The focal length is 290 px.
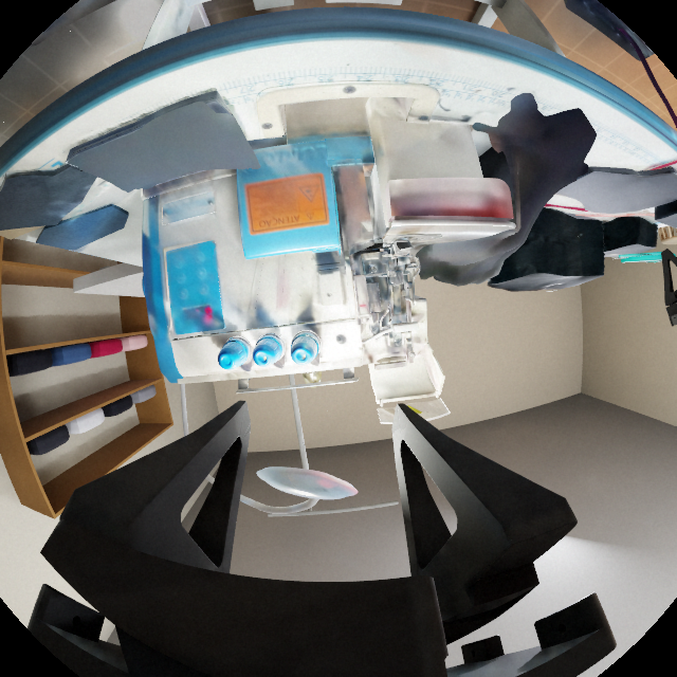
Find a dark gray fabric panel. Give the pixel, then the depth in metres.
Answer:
[110,160], 0.145 metres

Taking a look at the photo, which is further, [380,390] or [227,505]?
[380,390]

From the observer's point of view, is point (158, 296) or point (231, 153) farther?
point (158, 296)

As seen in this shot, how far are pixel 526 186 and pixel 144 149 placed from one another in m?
0.330

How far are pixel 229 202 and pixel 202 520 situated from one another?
0.781ft

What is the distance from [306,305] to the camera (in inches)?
9.49

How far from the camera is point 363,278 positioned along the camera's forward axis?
9.24 inches

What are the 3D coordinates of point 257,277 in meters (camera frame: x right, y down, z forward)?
(-0.068, -0.051, 0.235)

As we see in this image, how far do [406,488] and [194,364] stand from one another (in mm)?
224

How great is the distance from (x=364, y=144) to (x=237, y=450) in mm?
230

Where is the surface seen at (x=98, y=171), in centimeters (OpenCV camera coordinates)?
(-19.1, -13.3, 15.1)

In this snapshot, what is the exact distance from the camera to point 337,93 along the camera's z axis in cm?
15.1

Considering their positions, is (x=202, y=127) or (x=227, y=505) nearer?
(x=227, y=505)

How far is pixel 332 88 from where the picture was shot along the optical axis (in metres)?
0.145

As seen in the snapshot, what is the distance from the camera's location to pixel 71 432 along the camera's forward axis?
1.100 m

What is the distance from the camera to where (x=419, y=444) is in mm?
83

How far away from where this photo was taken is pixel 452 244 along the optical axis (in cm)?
25.0

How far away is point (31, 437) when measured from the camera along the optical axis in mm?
743
